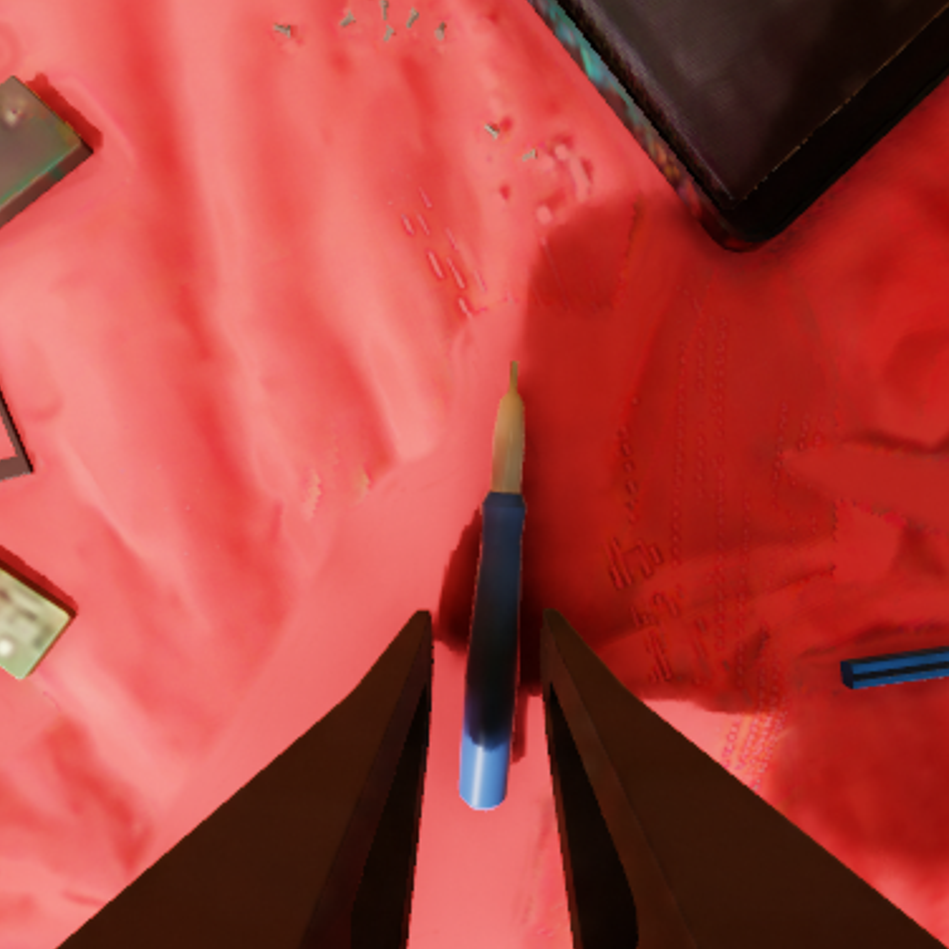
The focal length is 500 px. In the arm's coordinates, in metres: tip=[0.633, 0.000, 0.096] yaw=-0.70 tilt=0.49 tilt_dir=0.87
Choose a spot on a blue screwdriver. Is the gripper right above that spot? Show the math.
Blue screwdriver: at (508, 445)
Spot straight below the gripper: (486, 621)
Gap right in the image ~ 0.004 m
Gap up in the image ~ 0.040 m
Image right, in the arm's axes = (cos(yaw), sin(yaw)) = (cos(-0.70), sin(-0.70)) = (0.765, -0.644)
Image up, in the arm's axes = (-sin(yaw), cos(yaw)) = (0.644, 0.765)
Move = gap right * image right + gap up * image up = 0.004 * (0.765, -0.644) + 0.040 * (0.644, 0.765) = (0.029, 0.028) m
Target = tip + move = (0.633, 0.000) + (0.029, 0.028) = (0.662, 0.028) m
Length of the move = sqrt(0.029**2 + 0.028**2) = 0.040 m
Lined up (within 0.02 m)? 0.040 >= 0.02, so no
